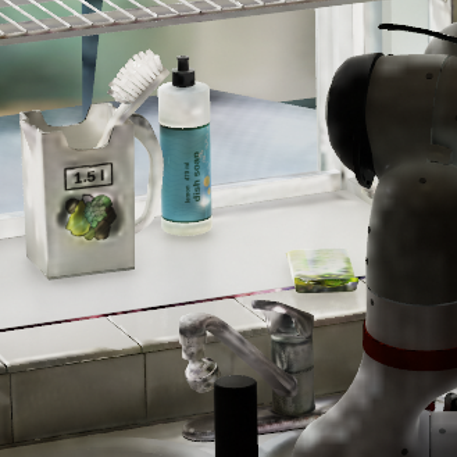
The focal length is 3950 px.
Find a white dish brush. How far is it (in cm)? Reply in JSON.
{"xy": [145, 67], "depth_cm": 449.1}
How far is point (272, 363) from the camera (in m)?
4.236
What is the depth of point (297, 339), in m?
4.291
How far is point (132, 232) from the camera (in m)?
4.533
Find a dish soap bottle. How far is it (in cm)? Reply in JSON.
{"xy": [181, 167], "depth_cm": 463.5}
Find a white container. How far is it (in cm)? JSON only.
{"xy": [86, 196], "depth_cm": 450.2}
